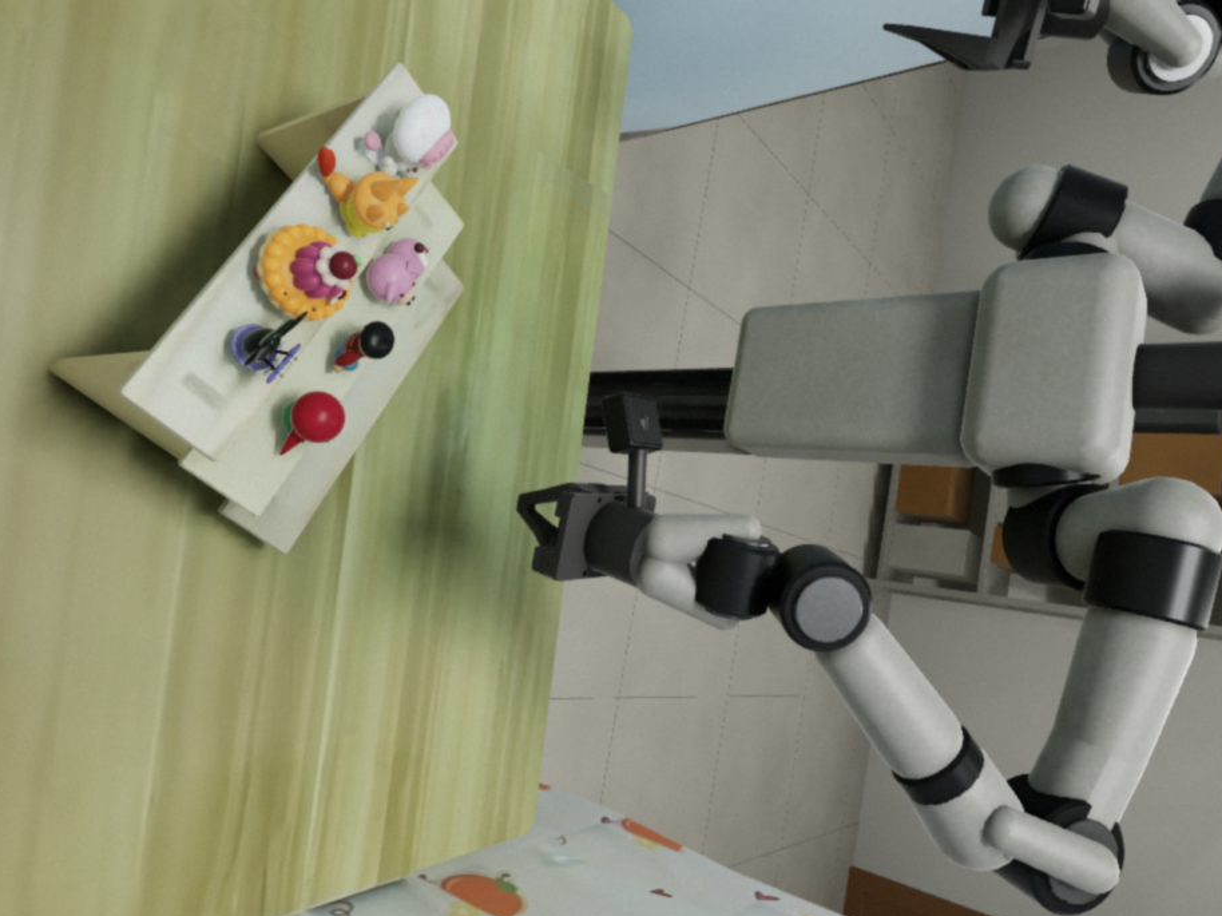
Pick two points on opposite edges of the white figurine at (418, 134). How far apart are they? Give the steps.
Real span ≈ 5.8 cm
Edges: (378, 165), (448, 113)
Span in pixels = √((448 − 378)² + (165 − 113)²) = 87 px
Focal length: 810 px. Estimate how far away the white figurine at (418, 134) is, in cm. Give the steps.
Depth = focal length × real span ÷ span in pixels = 810 × 5.8 ÷ 87 = 54.0 cm
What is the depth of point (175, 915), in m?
0.65
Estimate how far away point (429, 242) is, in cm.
65.6
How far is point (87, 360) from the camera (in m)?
0.51
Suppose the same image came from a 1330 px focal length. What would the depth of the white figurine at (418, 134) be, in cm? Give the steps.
Depth = focal length × real span ÷ span in pixels = 1330 × 5.8 ÷ 87 = 88.7 cm
